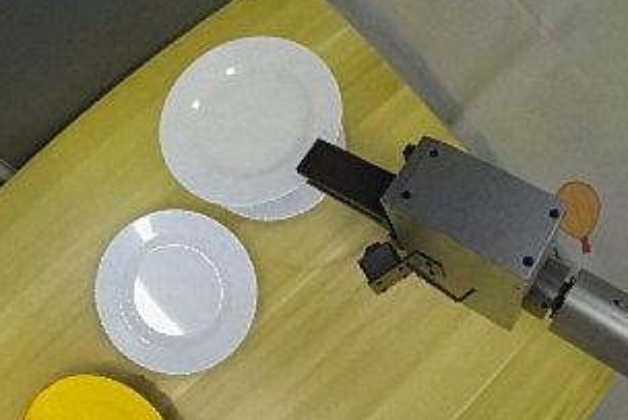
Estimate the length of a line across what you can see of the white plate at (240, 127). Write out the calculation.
Actual size ≈ 14.3 cm
Opposite edges: (195, 194), (303, 47)
Size in the image = √((303 − 195)² + (194 − 47)²) = 182 px
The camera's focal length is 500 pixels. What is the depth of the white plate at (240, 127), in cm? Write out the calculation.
Distance = focal length × actual size / size in the image = 500 × 14.3 / 182 = 39.3 cm
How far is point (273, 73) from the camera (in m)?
0.382
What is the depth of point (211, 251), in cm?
43.0
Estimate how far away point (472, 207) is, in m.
0.228
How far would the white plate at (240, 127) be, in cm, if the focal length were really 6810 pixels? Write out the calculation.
Distance = focal length × actual size / size in the image = 6810 × 14.3 / 182 = 535.1 cm
